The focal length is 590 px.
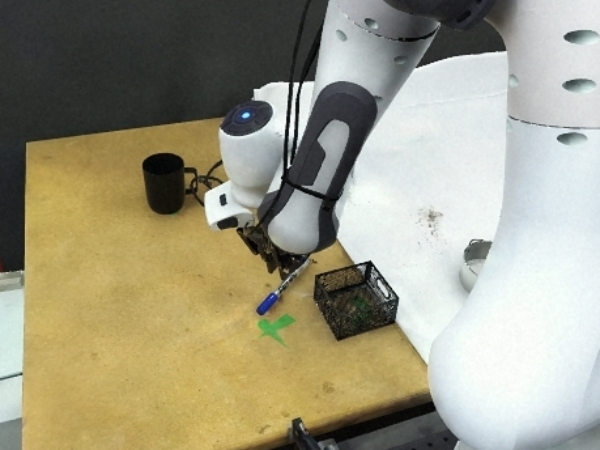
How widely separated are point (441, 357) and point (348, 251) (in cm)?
69.7

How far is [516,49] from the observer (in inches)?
15.27

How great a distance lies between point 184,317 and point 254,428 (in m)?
0.238

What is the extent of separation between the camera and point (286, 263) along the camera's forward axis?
95.9cm

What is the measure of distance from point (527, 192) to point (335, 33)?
0.826 ft

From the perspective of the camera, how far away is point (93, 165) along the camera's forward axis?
1328 mm

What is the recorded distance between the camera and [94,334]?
95.9 cm

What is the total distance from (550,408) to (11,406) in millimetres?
1061

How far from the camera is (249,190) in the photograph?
0.786m

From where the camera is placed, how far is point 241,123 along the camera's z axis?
725mm

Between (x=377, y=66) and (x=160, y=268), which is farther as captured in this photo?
(x=160, y=268)

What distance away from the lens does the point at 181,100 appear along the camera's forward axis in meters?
1.492

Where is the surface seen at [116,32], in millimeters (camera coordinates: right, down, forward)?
(-423, -446, 1328)

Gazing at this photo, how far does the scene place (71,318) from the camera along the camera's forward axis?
981 millimetres

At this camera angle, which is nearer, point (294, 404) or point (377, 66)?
point (377, 66)

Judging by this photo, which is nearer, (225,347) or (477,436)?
(477,436)

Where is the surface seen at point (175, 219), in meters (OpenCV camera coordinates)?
(-0.255, -0.012, 1.198)

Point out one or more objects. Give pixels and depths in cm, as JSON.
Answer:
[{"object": "black mesh basket", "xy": [318, 285], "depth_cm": 100.9}, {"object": "black cup", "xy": [158, 190], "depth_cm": 115.3}]
